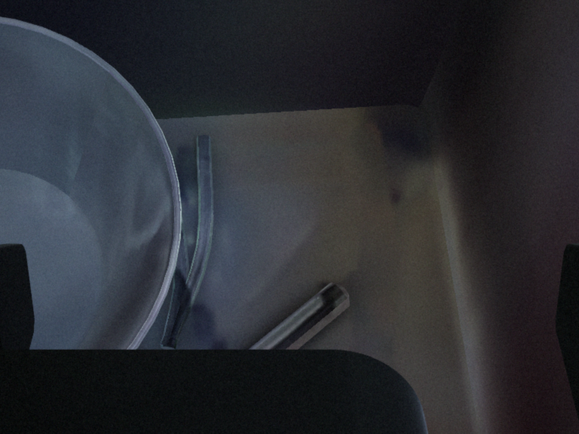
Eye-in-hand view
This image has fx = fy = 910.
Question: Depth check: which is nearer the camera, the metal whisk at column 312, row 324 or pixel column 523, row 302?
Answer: Pixel column 523, row 302

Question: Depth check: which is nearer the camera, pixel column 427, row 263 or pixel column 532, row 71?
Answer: Pixel column 532, row 71

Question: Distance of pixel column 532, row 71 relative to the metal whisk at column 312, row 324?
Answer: 21.2 centimeters

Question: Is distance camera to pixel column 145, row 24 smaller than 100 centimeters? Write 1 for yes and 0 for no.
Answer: 1

